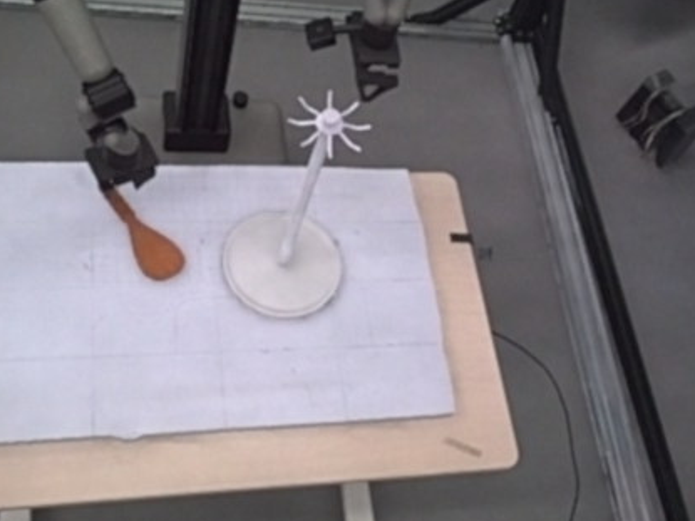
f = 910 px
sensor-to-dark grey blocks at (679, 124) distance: 2.7 metres
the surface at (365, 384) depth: 1.5 metres
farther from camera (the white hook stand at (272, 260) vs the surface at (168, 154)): The surface at (168, 154)
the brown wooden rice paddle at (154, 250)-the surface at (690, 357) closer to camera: The brown wooden rice paddle at (154, 250)
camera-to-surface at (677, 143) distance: 2.7 metres
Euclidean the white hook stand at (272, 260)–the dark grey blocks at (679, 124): 1.6 metres
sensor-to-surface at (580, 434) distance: 2.3 metres
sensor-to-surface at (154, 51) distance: 2.6 metres
